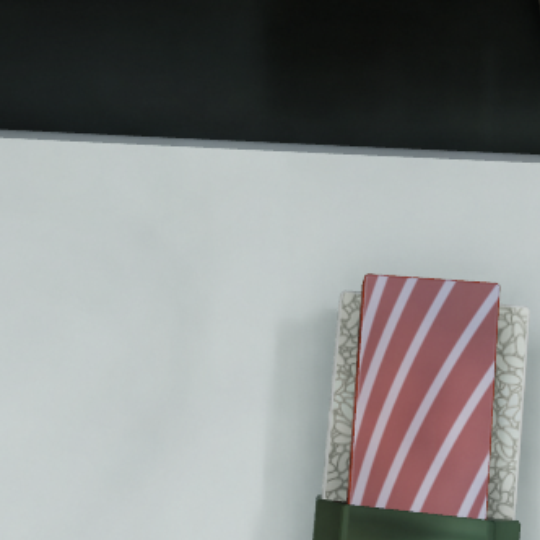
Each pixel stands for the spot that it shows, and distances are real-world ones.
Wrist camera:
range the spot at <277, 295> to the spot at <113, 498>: 5.5 centimeters
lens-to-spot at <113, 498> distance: 20.8 centimeters
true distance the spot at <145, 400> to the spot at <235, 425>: 2.0 centimeters
